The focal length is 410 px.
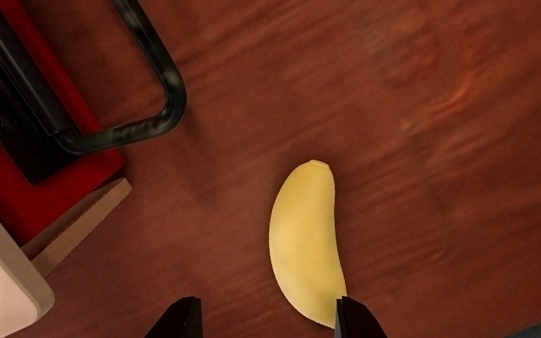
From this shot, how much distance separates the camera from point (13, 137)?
0.15 metres

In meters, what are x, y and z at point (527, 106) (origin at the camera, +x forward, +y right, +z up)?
(0.194, 0.121, 0.030)

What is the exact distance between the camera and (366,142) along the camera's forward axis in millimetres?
203

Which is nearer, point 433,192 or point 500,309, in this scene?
point 433,192

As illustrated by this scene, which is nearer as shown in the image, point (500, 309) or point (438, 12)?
point (438, 12)

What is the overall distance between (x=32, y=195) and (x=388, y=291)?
7.15 inches

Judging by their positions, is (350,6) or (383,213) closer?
(350,6)

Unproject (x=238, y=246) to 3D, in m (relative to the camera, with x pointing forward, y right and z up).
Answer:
(0.225, -0.017, -0.042)

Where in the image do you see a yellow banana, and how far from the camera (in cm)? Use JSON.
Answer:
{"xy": [303, 267], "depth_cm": 19.0}

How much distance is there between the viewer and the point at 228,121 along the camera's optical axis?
20.3cm

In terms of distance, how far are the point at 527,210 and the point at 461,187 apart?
3.8 centimetres

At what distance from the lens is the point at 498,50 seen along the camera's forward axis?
18.7 cm

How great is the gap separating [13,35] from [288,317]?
19.2cm

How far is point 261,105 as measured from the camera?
20.0 centimetres

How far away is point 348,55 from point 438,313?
152mm

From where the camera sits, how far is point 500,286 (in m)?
0.23

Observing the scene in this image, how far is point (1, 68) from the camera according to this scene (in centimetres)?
15.1

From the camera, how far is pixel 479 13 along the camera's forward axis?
0.18 m
